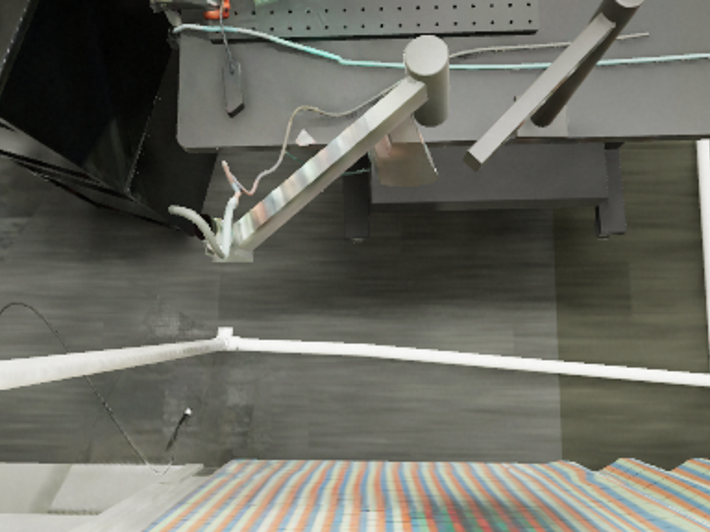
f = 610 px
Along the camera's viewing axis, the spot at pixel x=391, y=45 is 2.8 ft out.
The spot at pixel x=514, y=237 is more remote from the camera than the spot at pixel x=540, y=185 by 0.9 ft.
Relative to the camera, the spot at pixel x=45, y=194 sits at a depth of 6.1 ft.
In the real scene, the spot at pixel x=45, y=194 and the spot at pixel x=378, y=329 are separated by 3.6 ft, point to point.
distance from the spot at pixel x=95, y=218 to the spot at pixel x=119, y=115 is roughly 2.3 ft
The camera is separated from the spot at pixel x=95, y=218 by 6.0 ft.
